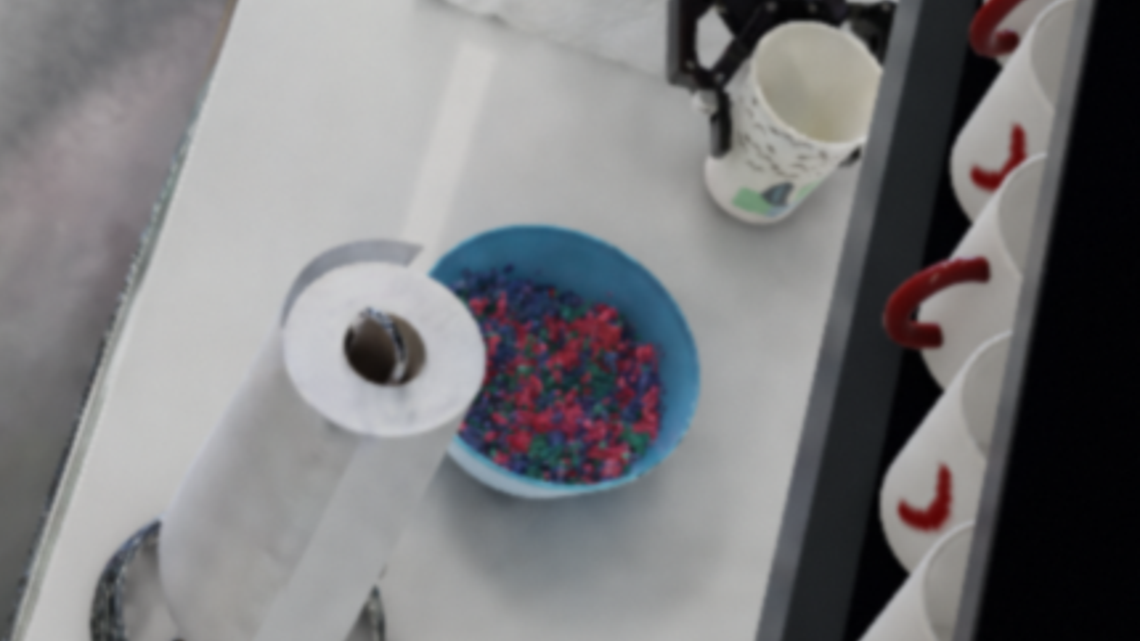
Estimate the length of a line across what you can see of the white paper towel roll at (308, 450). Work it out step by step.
True size ≈ 11.5 cm
Edge pixels: (225, 406), (416, 508)
Size in pixels = √((416 - 225)² + (508 - 406)²) = 217 px
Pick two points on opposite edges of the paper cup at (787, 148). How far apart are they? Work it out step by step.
True size ≈ 13.2 cm
Edge pixels: (756, 222), (838, 29)
Size in pixels = √((838 - 756)² + (222 - 29)²) = 210 px
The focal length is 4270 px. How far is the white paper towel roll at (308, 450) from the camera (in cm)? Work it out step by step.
Depth = focal length × true size / size in pixels = 4270 × 11.5 / 217 = 226.3 cm
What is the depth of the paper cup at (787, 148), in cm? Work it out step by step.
Depth = focal length × true size / size in pixels = 4270 × 13.2 / 210 = 268.4 cm
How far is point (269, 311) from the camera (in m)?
2.518
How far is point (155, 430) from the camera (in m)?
2.461
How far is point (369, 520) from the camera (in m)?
2.195
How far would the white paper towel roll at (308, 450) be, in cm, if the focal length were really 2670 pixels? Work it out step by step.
Depth = focal length × true size / size in pixels = 2670 × 11.5 / 217 = 141.5 cm
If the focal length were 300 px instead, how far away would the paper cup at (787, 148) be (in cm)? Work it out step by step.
Depth = focal length × true size / size in pixels = 300 × 13.2 / 210 = 18.9 cm
